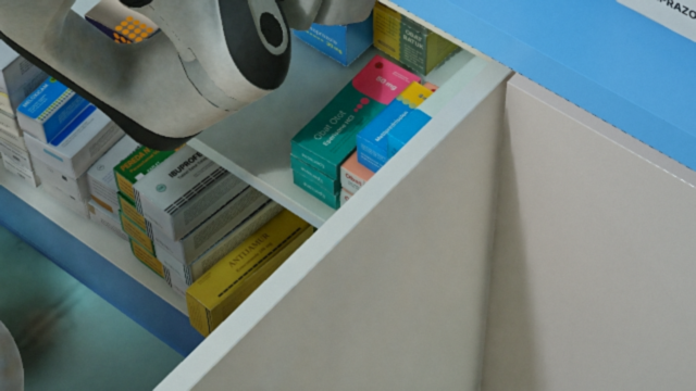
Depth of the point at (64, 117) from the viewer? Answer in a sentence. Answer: The camera is separated from the point at (64, 117) by 6.4 ft.
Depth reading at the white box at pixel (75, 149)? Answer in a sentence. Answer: The estimated depth of the white box at pixel (75, 149) from the camera is 6.4 ft.
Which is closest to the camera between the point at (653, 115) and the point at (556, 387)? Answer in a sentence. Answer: Looking at the point at (653, 115) and the point at (556, 387), the camera sits closer to the point at (653, 115).
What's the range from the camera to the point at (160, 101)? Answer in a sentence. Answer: The camera's distance to the point at (160, 101) comes out to 4.7 ft.
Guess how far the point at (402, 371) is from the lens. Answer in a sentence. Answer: The range from the camera to the point at (402, 371) is 4.4 ft.
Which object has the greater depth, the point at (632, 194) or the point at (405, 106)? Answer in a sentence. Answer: Given the point at (632, 194) and the point at (405, 106), the farther one from the lens is the point at (405, 106).
